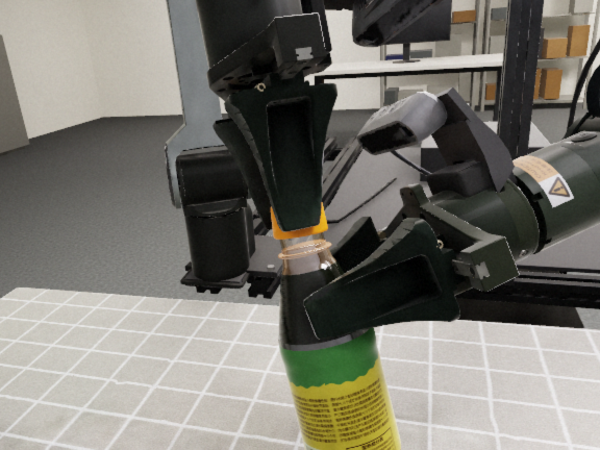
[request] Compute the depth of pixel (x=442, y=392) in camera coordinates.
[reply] The range from the camera to pixel (x=442, y=392) is 426 mm.
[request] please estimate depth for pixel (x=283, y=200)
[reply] Pixel (x=283, y=200) sits 262 mm from the camera.
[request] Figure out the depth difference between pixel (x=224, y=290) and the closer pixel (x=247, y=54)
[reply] How much farther pixel (x=224, y=290) is than pixel (x=247, y=54) from the camera: 1909 mm.
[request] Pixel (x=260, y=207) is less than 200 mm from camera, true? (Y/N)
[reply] N
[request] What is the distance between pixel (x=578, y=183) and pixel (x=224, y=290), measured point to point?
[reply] Measured point to point, pixel (x=578, y=183) and pixel (x=224, y=290) are 1937 mm apart.
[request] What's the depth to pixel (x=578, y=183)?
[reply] Looking through the camera, pixel (x=578, y=183) is about 294 mm away.
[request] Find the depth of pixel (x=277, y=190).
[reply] Pixel (x=277, y=190) appears at a camera distance of 260 mm.
